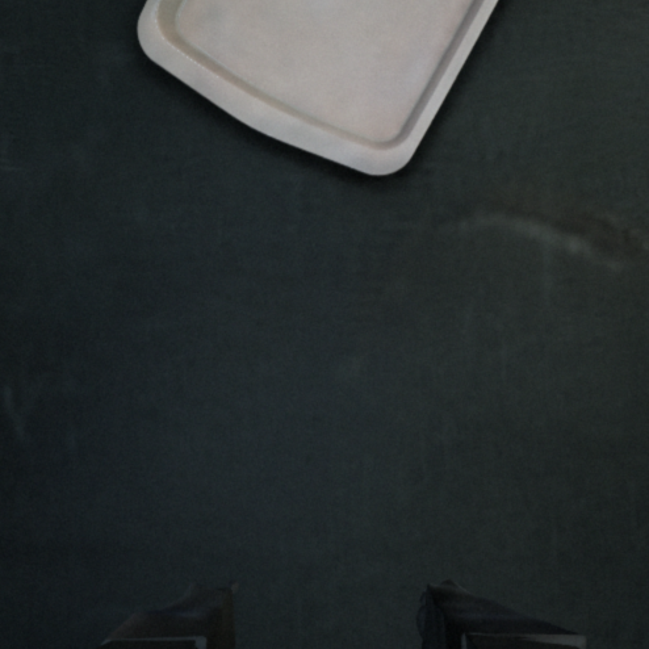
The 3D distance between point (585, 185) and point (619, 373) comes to 9.5 centimetres.
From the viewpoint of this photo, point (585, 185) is 31.2 centimetres away.
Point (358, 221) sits 31.4 centimetres from the camera.
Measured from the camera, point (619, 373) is 30.9 centimetres away.
